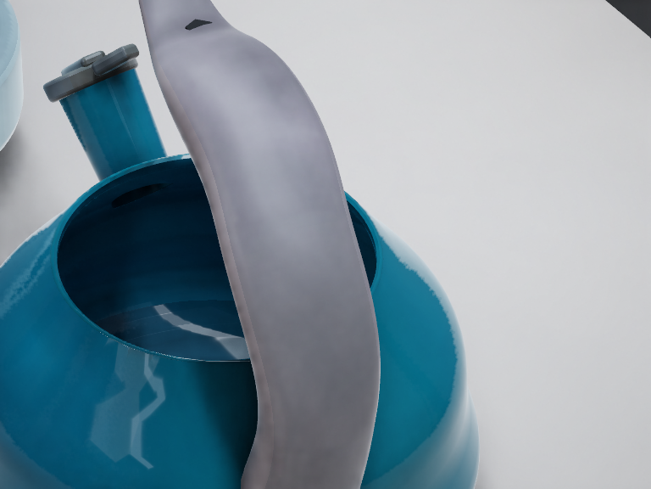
- the spot at (x=425, y=4) observed depth (inches): 28
- straight-line distance the spot at (x=215, y=463) to the spot at (x=24, y=14) (inches): 11
- the spot at (x=24, y=14) range from camera (inches): 27
- the spot at (x=234, y=123) depth from viewpoint (inches): 17
- depth reading for the spot at (x=539, y=399) (inches): 22
- the spot at (x=82, y=328) depth (inches): 18
